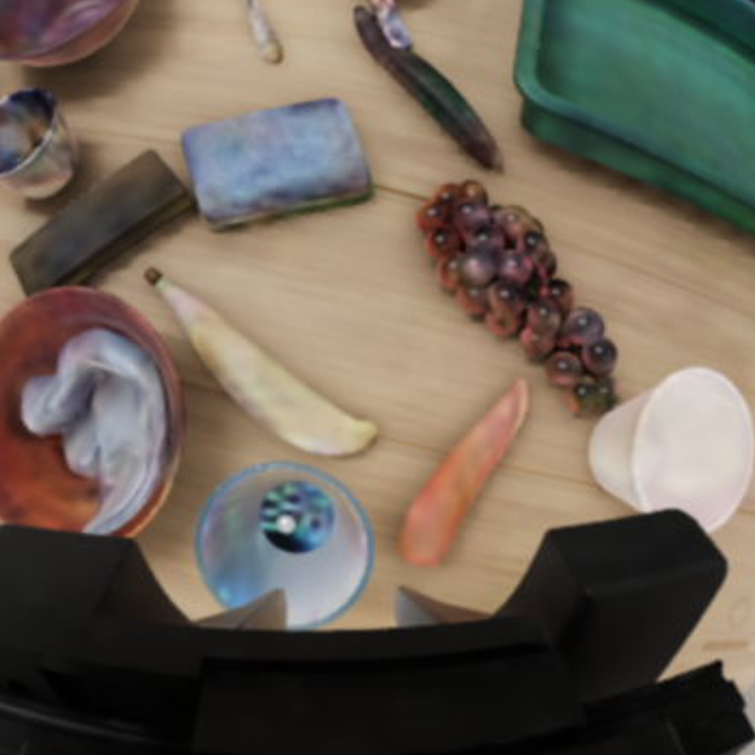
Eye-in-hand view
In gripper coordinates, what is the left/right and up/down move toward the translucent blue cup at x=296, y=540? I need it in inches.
Move 0.9 inches left and 3.5 inches down.
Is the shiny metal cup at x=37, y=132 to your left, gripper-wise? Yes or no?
yes
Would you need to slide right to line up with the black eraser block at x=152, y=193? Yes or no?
no
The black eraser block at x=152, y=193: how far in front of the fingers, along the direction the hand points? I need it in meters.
0.213 meters more.
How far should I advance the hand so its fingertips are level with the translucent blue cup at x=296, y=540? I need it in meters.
It's 0.116 meters.
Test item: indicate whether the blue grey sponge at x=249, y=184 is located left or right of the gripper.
Confirmed: left.
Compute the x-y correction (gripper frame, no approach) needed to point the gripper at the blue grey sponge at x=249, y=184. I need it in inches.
The gripper should go 2.1 inches left and 4.2 inches up.
